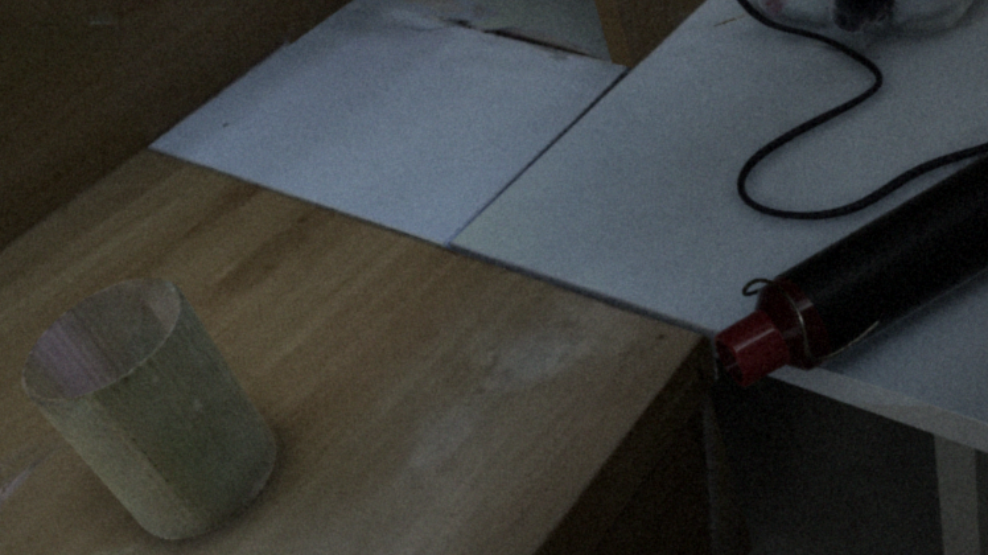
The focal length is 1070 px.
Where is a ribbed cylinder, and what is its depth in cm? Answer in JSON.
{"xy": [155, 369], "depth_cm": 41.5}
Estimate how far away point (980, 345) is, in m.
0.44
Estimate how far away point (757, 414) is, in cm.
72.5
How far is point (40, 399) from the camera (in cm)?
40.9
